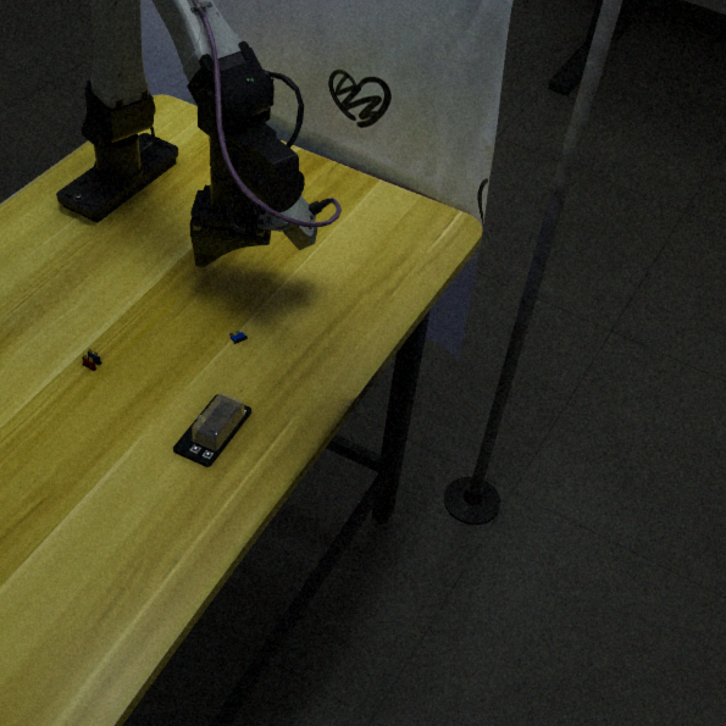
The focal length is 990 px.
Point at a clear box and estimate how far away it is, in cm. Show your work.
Pixel: (220, 413)
Opposite edges: (200, 444), (236, 397)
Apparent size = sqrt((236 - 200)^2 + (444 - 397)^2) = 59 px
True size: about 7.0 cm
Distance from the camera = focal length * true size / apparent size = 990 * 7.0 / 59 = 117.5 cm
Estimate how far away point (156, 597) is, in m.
1.026
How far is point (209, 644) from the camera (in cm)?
180.3
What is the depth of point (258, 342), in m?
1.281
